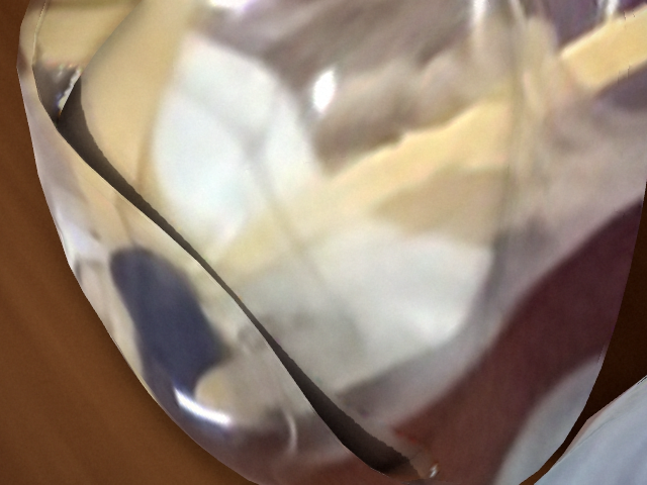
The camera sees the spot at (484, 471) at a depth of 0.270 meters.
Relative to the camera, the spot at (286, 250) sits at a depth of 0.287 meters.
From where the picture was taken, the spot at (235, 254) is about 0.293 meters away.
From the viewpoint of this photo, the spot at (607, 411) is 0.287 meters away.
